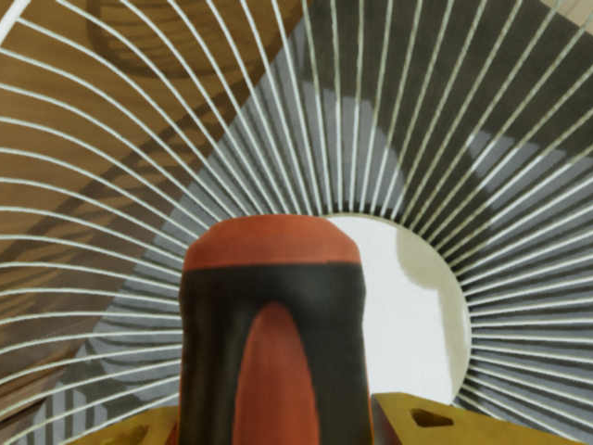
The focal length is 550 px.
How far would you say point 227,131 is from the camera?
0.17 metres

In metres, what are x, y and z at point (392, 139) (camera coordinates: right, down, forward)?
(0.028, -0.024, 0.160)

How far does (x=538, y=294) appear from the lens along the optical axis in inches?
5.92

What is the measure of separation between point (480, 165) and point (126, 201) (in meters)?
0.24

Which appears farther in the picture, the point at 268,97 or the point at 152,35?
the point at 152,35

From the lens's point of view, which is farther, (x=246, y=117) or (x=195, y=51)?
(x=195, y=51)

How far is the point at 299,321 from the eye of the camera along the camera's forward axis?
2.84 inches

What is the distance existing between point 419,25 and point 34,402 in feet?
1.41

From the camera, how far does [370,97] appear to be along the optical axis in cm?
16.1

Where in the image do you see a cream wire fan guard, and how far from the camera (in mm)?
[406, 341], 159 mm

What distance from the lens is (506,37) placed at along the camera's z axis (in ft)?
0.48

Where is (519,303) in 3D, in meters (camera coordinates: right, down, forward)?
(0.062, 0.022, 0.152)

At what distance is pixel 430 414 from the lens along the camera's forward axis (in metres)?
0.08

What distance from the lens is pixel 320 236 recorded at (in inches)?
3.00

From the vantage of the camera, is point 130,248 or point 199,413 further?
point 130,248

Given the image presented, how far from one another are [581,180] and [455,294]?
44 millimetres

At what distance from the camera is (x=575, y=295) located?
0.15 metres

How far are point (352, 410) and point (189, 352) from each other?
0.078 ft
